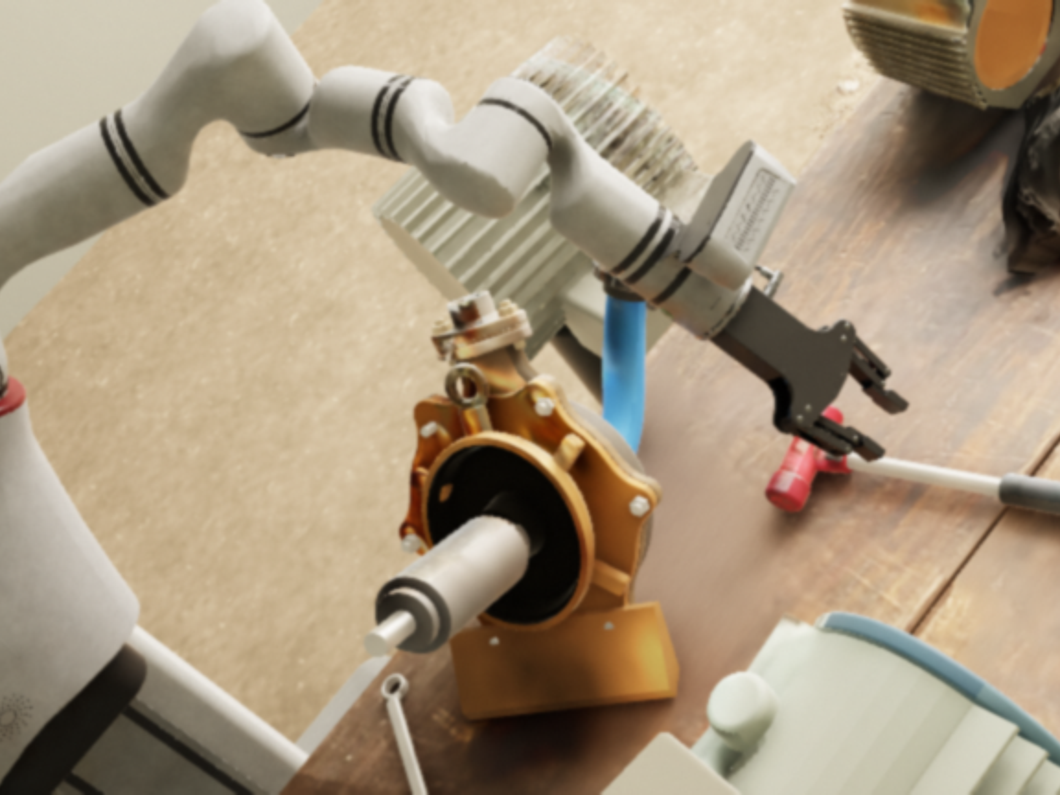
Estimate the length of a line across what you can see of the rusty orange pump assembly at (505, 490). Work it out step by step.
Physical span: about 31.6 cm
Endpoints: (487, 291), (526, 713)
Apparent span = sqrt((526 - 487)^2 + (713 - 291)^2) = 424 px
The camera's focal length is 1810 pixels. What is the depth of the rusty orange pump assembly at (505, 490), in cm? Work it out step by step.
Depth = focal length * physical span / apparent span = 1810 * 31.6 / 424 = 134.9 cm
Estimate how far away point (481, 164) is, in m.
1.14
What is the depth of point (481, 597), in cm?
121.2
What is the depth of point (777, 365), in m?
1.23
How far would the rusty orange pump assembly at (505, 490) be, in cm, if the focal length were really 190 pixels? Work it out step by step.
Depth = focal length * physical span / apparent span = 190 * 31.6 / 424 = 14.2 cm
